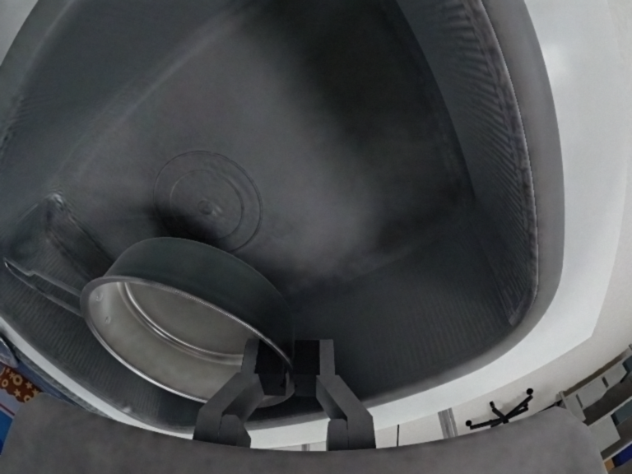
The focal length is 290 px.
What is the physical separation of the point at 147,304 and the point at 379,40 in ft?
0.524

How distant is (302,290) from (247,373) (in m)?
0.078

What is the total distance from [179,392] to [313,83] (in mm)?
162

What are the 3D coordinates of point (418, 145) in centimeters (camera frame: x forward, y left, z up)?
(12.0, -4.5, 4.0)

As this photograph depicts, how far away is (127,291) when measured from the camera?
124mm

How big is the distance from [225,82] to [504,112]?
0.330ft

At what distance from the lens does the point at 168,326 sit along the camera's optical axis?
0.139 meters

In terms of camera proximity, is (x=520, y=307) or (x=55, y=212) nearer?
(x=520, y=307)

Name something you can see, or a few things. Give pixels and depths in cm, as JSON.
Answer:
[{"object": "round metal container", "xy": [170, 333], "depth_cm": 14.4}]

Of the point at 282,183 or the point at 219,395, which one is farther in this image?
the point at 282,183

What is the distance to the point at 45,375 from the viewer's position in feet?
0.435

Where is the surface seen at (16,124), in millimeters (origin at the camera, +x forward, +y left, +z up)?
(50, 88, 33)

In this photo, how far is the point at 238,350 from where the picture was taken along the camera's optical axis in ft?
0.475

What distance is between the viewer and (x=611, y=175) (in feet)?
0.188

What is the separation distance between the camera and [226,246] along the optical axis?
15.0 cm

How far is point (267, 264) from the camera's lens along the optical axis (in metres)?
0.156

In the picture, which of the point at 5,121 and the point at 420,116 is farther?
the point at 420,116

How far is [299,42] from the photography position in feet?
0.316
